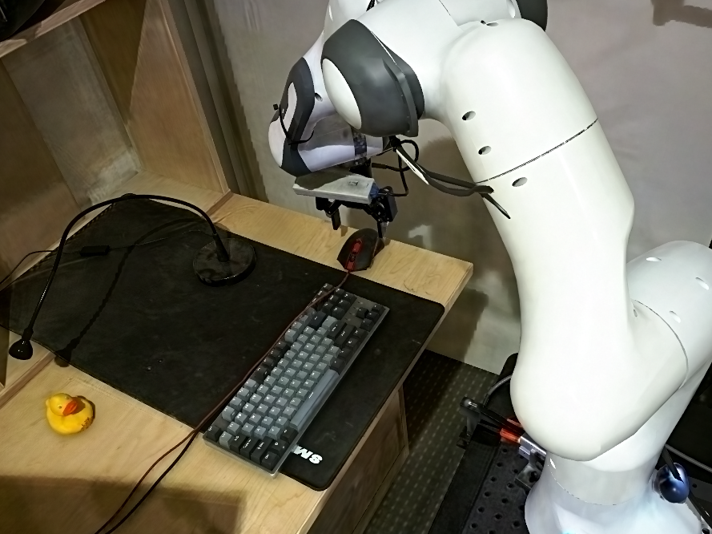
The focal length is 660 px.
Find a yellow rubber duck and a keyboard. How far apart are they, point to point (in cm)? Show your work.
Yellow rubber duck: at (73, 421), depth ≈ 103.9 cm
Keyboard: at (306, 362), depth ≈ 106.5 cm
Difference in the image plane ≈ 37.4 cm
Depth difference = 106.5 − 103.9 = 2.6 cm
Straight-line distance = √(difference in the image plane² + depth difference²) = √(37.4² + 2.6²) = 37.5 cm
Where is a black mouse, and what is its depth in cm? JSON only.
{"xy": [366, 248], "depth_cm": 124.8}
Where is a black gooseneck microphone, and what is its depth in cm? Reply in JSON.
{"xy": [214, 268], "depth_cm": 126.1}
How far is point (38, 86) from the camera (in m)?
1.310
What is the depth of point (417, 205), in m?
1.686
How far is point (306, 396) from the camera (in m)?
1.023
